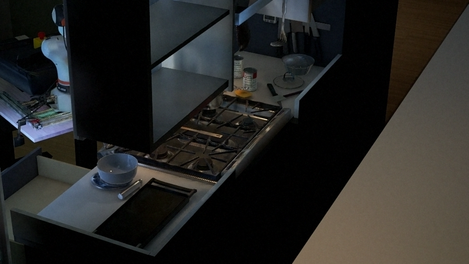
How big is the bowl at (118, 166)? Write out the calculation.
True size ≈ 16.9 cm
Opposite edges: (97, 168), (137, 168)
Size in the image = 137 − 97 = 40 px
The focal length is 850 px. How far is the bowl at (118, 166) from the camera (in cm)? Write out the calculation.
Depth = focal length × true size / size in the image = 850 × 16.9 / 40 = 359.1 cm
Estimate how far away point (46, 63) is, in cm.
443.8
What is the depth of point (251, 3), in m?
3.412
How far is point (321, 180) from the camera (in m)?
4.976
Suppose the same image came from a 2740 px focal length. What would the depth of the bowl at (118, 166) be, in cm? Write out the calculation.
Depth = focal length × true size / size in the image = 2740 × 16.9 / 40 = 1157.6 cm
